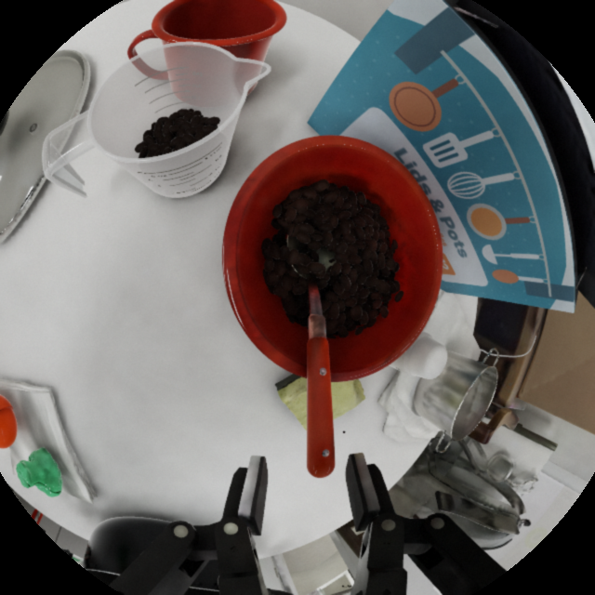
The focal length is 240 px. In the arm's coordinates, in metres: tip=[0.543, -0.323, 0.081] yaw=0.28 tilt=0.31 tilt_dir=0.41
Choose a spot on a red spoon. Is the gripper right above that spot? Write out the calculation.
Red spoon: at (320, 373)
Where the gripper would land: (267, 380)
Error right in the picture ≈ 0.019 m
Error up in the picture ≈ 0.036 m
Picture right, in the arm's axes = (cos(yaw), sin(yaw)) = (cos(0.28), sin(0.28)) = (0.961, 0.276)
Picture up, in the arm's axes = (-sin(yaw), cos(yaw)) = (-0.276, 0.961)
Move = error right * picture right + error up * picture up = 0.019 * (0.961, 0.276) + 0.036 * (-0.276, 0.961) = (0.008, 0.040) m
Goal = tip + move = (0.543, -0.323) + (0.008, 0.040) = (0.551, -0.283) m
Distance to move = sqrt(0.008^2 + 0.040^2) = 0.041 m
Lined up (within 0.02 m)? 0.041 >= 0.02, so no
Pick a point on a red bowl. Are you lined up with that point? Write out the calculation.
Red bowl: at (247, 220)
Where the gripper would land: (267, 380)
Error right in the picture ≈ -0.017 m
Error up in the picture ≈ 0.123 m
Picture right, in the arm's axes = (cos(yaw), sin(yaw)) = (cos(0.28), sin(0.28)) = (0.961, 0.276)
Picture up, in the arm's axes = (-sin(yaw), cos(yaw)) = (-0.276, 0.961)
Move = error right * picture right + error up * picture up = -0.017 * (0.961, 0.276) + 0.123 * (-0.276, 0.961) = (-0.050, 0.114) m
Goal = tip + move = (0.543, -0.323) + (-0.050, 0.114) = (0.493, -0.209) m
Distance to move = sqrt((-0.050)^2 + 0.114^2) = 0.124 m
Lined up (within 0.02 m)? 0.124 >= 0.02, so no
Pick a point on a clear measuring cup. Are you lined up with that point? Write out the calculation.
Clear measuring cup: at (135, 110)
Where the gripper would land: (267, 380)
Error right in the picture ≈ -0.096 m
Error up in the picture ≈ 0.205 m
Picture right, in the arm's axes = (cos(yaw), sin(yaw)) = (cos(0.28), sin(0.28)) = (0.961, 0.276)
Picture up, in the arm's axes = (-sin(yaw), cos(yaw)) = (-0.276, 0.961)
Move = error right * picture right + error up * picture up = -0.096 * (0.961, 0.276) + 0.205 * (-0.276, 0.961) = (-0.149, 0.171) m
Goal = tip + move = (0.543, -0.323) + (-0.149, 0.171) = (0.394, -0.152) m
Distance to move = sqrt((-0.149)^2 + 0.171^2) = 0.227 m
Lined up (within 0.02 m)? 0.227 >= 0.02, so no
